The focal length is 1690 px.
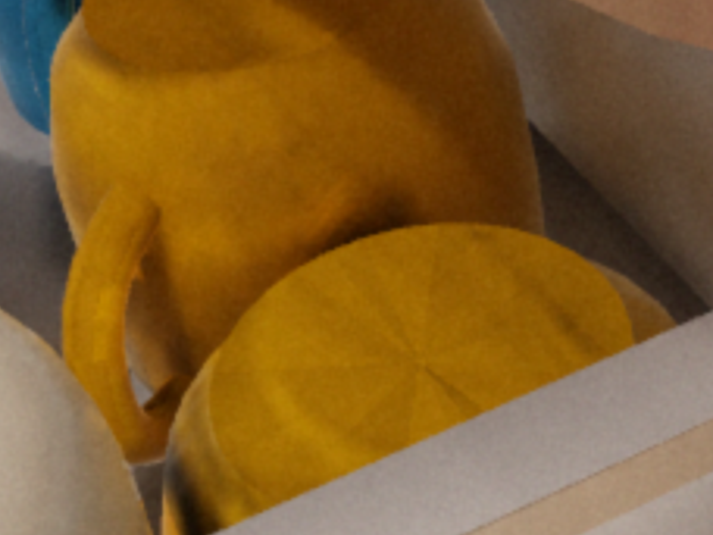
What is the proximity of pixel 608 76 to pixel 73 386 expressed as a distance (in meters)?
0.14

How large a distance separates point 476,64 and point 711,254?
55 mm

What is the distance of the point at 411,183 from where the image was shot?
279 mm

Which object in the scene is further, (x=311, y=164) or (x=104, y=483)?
(x=311, y=164)

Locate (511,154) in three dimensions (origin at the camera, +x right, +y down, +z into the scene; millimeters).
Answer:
(27, -20, 297)

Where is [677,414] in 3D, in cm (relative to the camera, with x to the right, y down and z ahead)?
(3.2, 1.5, 16.5)

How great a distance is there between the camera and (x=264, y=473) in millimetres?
218

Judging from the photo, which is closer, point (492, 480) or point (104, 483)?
point (492, 480)

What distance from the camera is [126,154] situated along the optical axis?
0.913ft

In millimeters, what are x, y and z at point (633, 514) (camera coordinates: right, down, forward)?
(28, 25, 167)

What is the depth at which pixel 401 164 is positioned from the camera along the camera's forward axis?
0.28 m

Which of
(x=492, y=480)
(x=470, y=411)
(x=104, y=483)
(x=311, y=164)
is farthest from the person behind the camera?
(x=311, y=164)

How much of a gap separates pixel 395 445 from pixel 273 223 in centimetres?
6.8

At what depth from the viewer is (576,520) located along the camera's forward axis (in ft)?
0.54

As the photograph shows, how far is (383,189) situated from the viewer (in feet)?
0.91

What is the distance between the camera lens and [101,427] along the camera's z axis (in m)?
0.20

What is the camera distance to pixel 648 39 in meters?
0.29

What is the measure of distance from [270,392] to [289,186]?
2.09 inches

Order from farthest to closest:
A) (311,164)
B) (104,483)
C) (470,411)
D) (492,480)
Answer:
(311,164)
(470,411)
(104,483)
(492,480)

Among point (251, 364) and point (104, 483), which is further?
point (251, 364)

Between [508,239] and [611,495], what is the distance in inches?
3.32

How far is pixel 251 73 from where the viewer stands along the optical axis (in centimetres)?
27.1

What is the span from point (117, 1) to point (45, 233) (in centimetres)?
8.4
